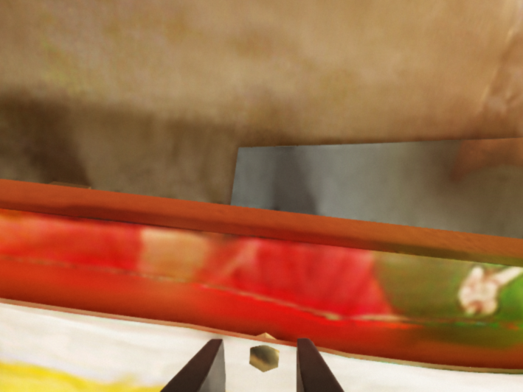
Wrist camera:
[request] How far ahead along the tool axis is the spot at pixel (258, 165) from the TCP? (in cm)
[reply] 30.9 centimetres.
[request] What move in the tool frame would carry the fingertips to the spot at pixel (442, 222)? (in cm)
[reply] Right: 18.1 centimetres, down: 10.7 centimetres and forward: 30.9 centimetres.
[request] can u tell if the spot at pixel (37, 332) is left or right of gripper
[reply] Left.
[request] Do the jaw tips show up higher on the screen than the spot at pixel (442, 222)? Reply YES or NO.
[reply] NO.
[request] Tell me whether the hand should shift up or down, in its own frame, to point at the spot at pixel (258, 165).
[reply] Down.
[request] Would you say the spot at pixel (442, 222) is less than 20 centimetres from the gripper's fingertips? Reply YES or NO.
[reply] NO.
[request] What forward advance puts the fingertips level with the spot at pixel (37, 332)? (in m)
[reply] 0.008 metres.
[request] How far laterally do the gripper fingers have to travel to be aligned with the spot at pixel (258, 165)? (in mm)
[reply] Left: 21 millimetres.
